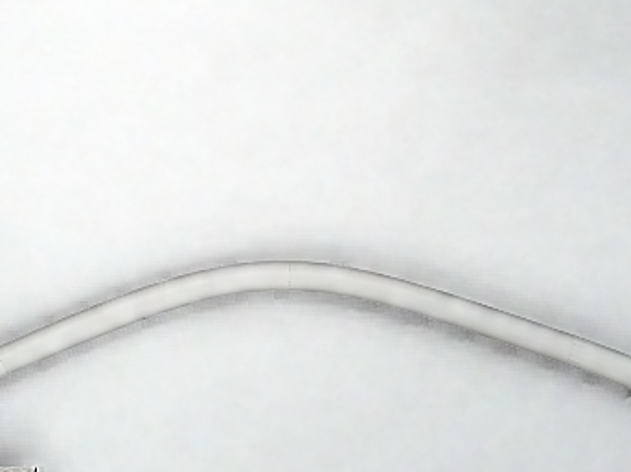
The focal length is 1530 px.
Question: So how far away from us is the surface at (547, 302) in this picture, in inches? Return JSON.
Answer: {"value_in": 8.9}

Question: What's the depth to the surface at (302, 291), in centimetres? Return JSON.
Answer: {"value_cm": 22.1}

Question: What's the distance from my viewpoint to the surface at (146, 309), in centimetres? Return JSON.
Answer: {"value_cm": 21.8}

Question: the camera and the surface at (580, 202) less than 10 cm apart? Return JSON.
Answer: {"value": false}

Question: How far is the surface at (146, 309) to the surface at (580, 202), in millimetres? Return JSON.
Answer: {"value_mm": 66}

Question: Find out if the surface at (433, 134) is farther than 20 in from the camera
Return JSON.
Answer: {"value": false}

